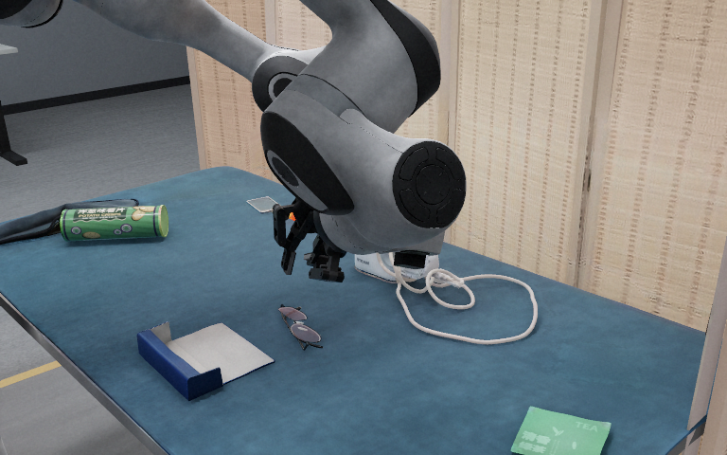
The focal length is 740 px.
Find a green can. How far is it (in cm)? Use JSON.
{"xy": [92, 219], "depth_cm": 147.2}
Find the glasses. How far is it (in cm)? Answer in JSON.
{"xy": [304, 335], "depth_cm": 109.3}
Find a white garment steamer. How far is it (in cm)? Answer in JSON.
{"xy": [398, 271], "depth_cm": 117.8}
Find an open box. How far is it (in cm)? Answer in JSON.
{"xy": [220, 359], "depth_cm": 105.8}
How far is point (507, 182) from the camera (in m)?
1.666
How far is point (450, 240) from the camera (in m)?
1.926
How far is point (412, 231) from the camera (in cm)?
58.8
